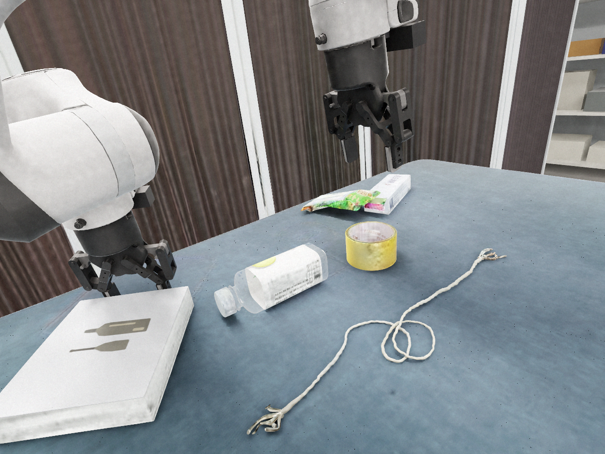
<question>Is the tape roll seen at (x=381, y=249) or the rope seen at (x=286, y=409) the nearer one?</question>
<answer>Looks like the rope.</answer>
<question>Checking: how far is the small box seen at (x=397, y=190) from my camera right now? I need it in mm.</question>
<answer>Maybe 822 mm.</answer>
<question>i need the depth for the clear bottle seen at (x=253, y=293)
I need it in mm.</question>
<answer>About 478 mm.</answer>
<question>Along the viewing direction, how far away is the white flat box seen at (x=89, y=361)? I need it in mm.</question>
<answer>The white flat box seen at (x=89, y=361) sits about 395 mm away.</answer>
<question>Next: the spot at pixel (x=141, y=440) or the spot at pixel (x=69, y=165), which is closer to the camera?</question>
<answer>It looks like the spot at pixel (x=69, y=165) is nearer.</answer>
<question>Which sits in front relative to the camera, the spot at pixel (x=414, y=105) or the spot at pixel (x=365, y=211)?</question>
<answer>That's the spot at pixel (x=365, y=211).</answer>
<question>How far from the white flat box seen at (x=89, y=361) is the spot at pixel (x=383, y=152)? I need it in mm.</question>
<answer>It comes to 1438 mm.</answer>
